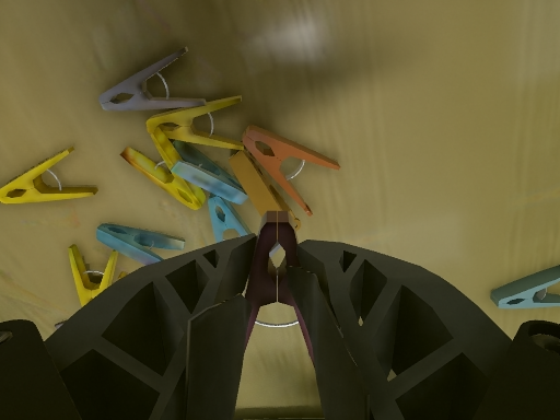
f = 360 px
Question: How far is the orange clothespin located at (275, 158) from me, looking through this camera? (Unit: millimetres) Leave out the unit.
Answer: 211

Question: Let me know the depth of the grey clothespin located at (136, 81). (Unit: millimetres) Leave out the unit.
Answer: 188

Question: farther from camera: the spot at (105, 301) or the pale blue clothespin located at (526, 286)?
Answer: pale blue clothespin located at (526, 286)

